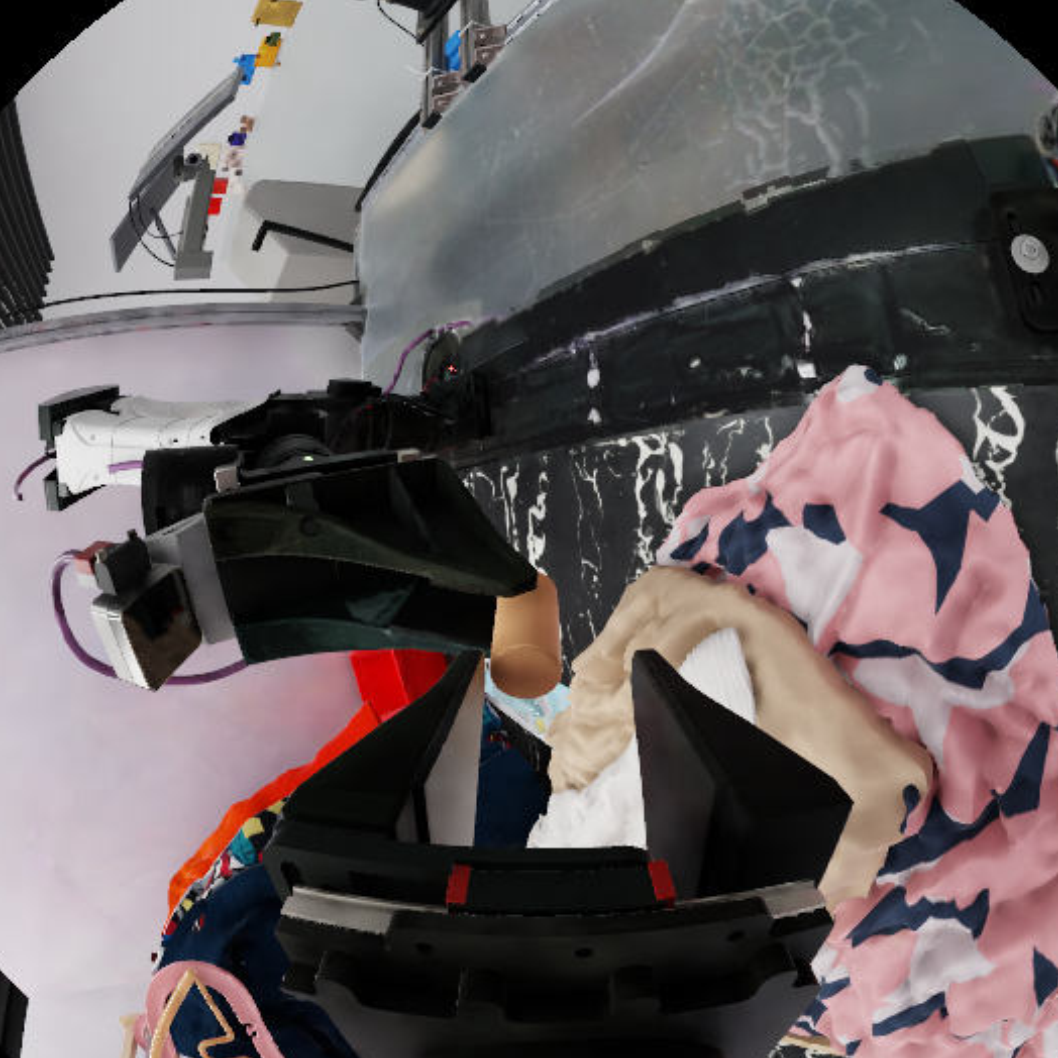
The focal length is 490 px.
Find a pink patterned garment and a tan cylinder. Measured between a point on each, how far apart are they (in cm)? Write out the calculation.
Pink patterned garment: at (992, 885), depth ≈ 13.2 cm
Tan cylinder: at (521, 628), depth ≈ 13.9 cm
Offset in the image plane ≈ 26.3 cm
Depth offset = 13.9 − 13.2 = 0.7 cm
Straight-line distance = √(offset in the image plane² + depth offset²) = √(26.3² + 0.7²) = 26.3 cm
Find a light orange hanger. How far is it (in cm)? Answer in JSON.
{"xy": [178, 992], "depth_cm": 17.5}
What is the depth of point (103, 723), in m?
0.463
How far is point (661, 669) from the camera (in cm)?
12.5
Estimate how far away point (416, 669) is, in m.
0.577
